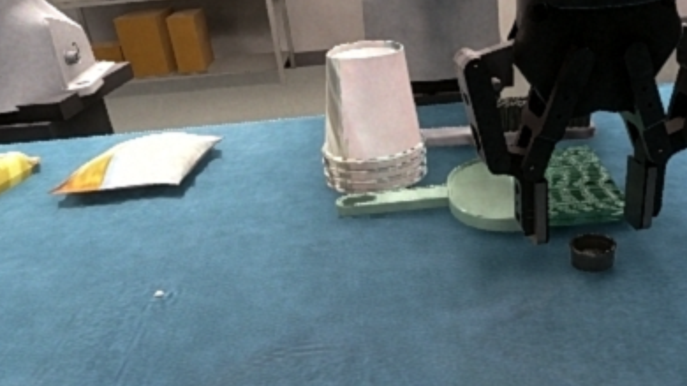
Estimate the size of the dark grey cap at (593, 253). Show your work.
True size ≈ 2.5 cm
Endpoints: (569, 253), (616, 253)
Size in the image = 616 - 569 = 47 px
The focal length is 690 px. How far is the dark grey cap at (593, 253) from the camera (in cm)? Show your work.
Depth = focal length * true size / size in the image = 690 * 2.5 / 47 = 36.7 cm
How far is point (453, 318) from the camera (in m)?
0.353
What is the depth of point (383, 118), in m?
0.483
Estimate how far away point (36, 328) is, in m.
0.377
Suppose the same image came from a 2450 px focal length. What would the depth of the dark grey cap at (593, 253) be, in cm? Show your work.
Depth = focal length * true size / size in the image = 2450 * 2.5 / 47 = 130.3 cm
